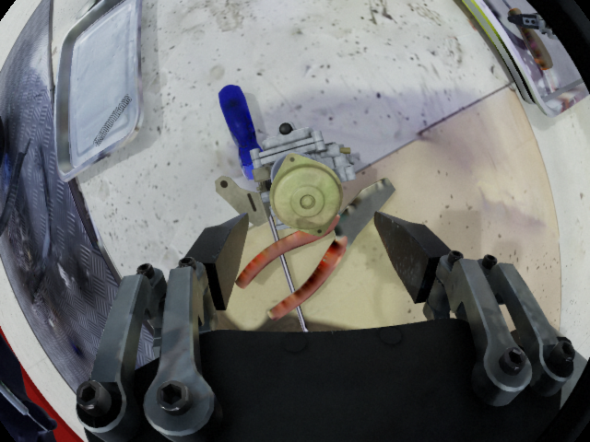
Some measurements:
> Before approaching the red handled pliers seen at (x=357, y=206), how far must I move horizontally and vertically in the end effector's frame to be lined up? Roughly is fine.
Go 5 cm to the right and 3 cm down.
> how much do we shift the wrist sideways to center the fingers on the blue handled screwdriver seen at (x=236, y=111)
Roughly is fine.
Maybe 6 cm to the left.
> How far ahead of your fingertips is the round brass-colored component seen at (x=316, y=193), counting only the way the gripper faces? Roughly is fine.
That'd be 3 cm.
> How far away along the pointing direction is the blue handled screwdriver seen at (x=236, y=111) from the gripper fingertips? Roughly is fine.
That'd be 11 cm.
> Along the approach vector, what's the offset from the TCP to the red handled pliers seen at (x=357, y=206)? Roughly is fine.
Roughly 9 cm ahead of the tips.
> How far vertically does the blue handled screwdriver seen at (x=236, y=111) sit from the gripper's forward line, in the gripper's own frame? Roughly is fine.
Should be 6 cm up.
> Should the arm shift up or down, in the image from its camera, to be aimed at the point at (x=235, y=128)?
Direction: up.
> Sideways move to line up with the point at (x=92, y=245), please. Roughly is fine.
33 cm to the left or so.
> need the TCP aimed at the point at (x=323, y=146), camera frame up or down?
Up from the camera's view.
